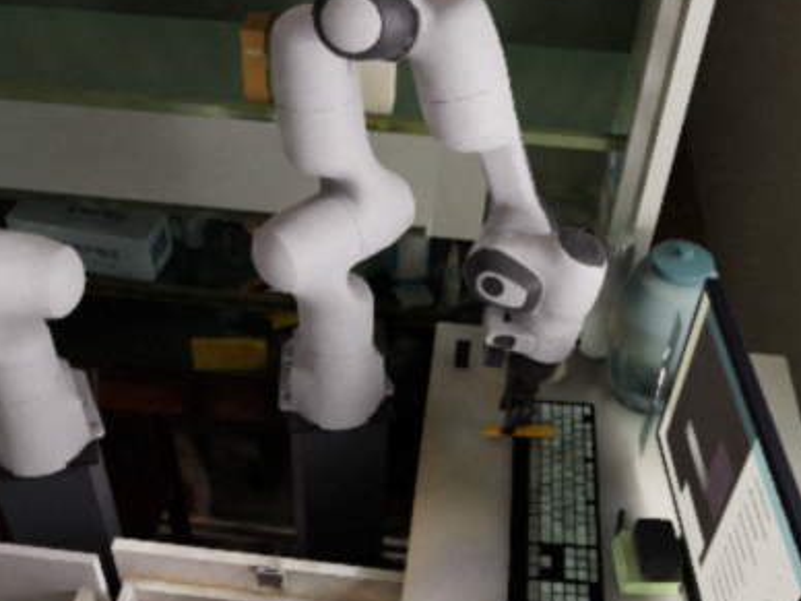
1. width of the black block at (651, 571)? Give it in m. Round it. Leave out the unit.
0.1
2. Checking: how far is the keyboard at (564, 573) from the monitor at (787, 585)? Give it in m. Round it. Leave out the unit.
0.4
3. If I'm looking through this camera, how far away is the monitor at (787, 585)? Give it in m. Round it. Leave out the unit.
1.0
